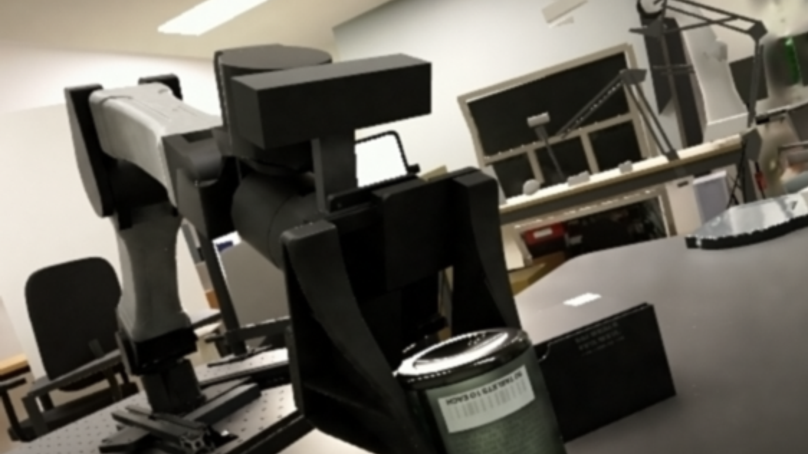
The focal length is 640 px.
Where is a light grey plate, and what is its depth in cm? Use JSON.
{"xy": [784, 211], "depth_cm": 98.6}
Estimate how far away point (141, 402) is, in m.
1.10
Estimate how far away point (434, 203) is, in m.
0.31
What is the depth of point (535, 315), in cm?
55.0
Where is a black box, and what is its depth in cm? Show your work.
Position in the image: (598, 374)
Opposite edges: (590, 327), (625, 416)
Apparent size = sqrt((625 - 590)^2 + (416 - 327)^2) = 96 px
True size: about 7.4 cm
Distance from the camera = focal length * true size / apparent size = 640 * 7.4 / 96 = 49.3 cm
